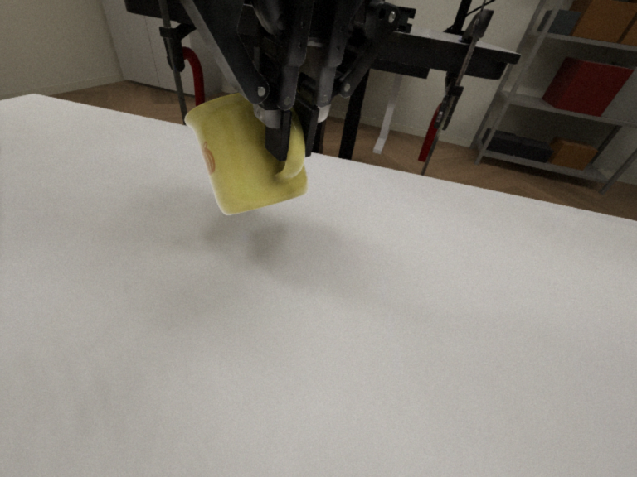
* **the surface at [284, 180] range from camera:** 8.9 inches.
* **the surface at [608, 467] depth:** 6.8 inches.
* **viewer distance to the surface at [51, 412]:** 6.3 inches.
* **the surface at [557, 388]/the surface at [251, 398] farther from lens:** The surface at [557, 388].
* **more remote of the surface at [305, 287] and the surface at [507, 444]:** The surface at [305, 287].
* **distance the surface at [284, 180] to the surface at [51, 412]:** 8.0 inches.
